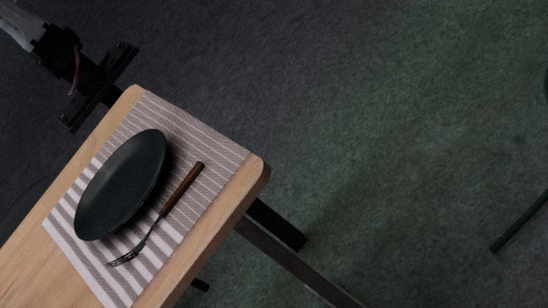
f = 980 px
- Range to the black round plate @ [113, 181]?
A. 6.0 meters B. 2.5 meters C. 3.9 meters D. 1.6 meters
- D. 1.6 meters
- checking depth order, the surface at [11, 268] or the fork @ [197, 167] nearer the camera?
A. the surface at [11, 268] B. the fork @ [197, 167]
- B. the fork @ [197, 167]
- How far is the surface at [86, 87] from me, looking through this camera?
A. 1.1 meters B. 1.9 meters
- B. 1.9 meters
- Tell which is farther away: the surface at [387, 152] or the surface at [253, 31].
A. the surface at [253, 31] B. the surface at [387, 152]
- A. the surface at [253, 31]
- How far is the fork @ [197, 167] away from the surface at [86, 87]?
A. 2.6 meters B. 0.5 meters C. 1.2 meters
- B. 0.5 meters
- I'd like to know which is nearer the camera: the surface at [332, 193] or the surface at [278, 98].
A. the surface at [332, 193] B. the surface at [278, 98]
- A. the surface at [332, 193]
